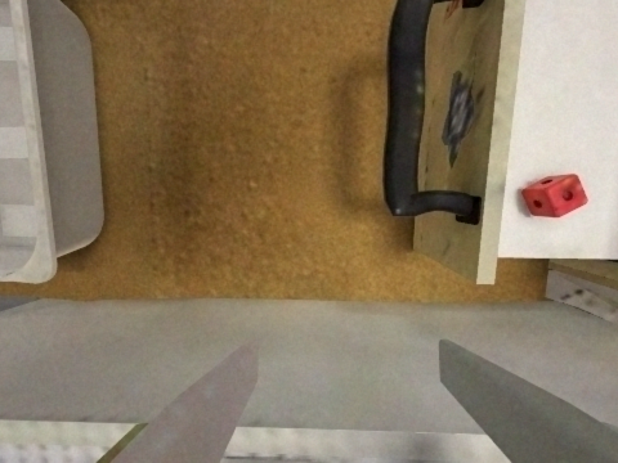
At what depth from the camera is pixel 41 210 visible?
30.3 cm

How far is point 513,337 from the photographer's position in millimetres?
267

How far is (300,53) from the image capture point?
1.168 feet

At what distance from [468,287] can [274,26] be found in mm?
495

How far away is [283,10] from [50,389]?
49.8cm

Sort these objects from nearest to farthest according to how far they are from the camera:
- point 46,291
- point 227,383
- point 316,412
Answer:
1. point 227,383
2. point 316,412
3. point 46,291

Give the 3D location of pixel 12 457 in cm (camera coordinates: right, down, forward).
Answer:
(-20.5, 15.8, 18.1)

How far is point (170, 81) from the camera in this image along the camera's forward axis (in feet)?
1.23

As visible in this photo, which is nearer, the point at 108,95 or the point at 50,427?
the point at 50,427

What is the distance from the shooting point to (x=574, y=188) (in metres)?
0.22

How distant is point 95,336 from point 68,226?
0.522 feet

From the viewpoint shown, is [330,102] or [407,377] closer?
[407,377]

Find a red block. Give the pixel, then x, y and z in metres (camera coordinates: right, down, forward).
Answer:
(554, 196), at (0.243, -0.035, 0.224)

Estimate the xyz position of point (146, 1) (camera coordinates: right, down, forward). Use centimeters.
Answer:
(-23.1, -33.2, 36.4)

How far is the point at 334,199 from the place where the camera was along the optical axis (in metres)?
0.38

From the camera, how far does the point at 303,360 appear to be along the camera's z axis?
0.767ft

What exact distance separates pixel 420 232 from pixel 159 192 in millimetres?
405

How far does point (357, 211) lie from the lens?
376 mm
